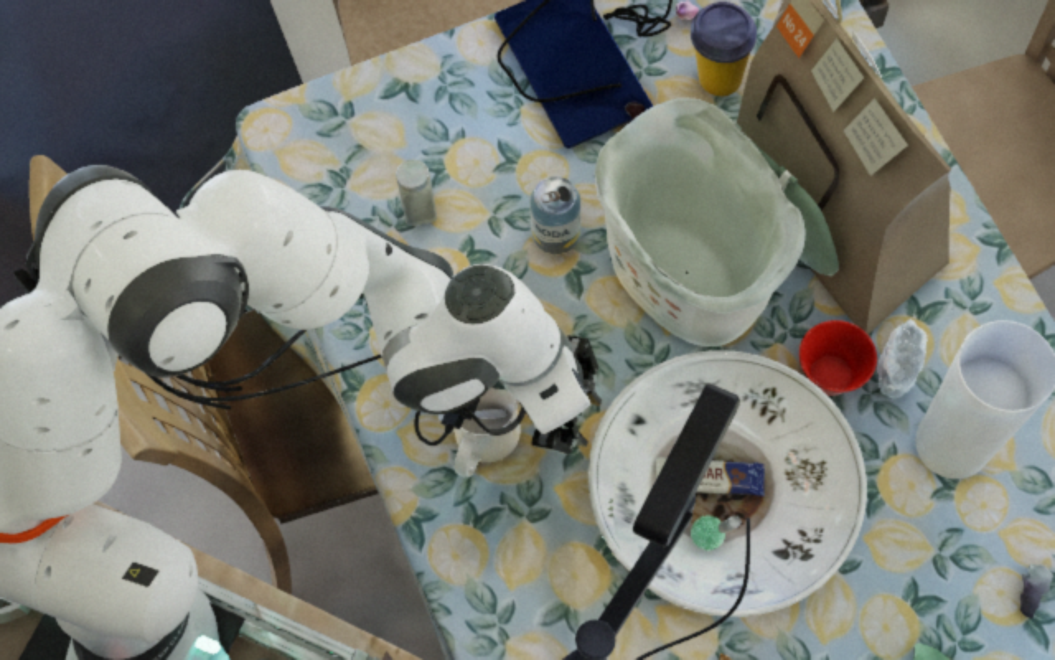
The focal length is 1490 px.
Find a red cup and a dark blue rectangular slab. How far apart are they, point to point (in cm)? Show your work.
Red cup: pixel (838, 344), depth ≈ 189.7 cm
Dark blue rectangular slab: pixel (551, 58), depth ≈ 210.7 cm
Difference in the image plane ≈ 54.0 cm
Depth difference = 210.7 − 189.7 = 21.0 cm
Distance = √(difference in the image plane² + depth difference²) = √(54.0² + 21.0²) = 57.9 cm
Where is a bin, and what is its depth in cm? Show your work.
Position in the image: (722, 185)
Opposite edges: (634, 257), (766, 161)
Apparent span = √((766 − 634)² + (257 − 161)²) = 163 px
Actual span ≈ 19.4 cm
Depth = focal length × actual span ÷ apparent span = 1490 × 19.4 ÷ 163 = 177.3 cm
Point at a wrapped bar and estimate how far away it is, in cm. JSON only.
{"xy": [750, 484], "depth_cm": 182.9}
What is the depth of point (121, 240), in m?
1.21
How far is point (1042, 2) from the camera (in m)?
3.03
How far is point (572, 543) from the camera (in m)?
1.84
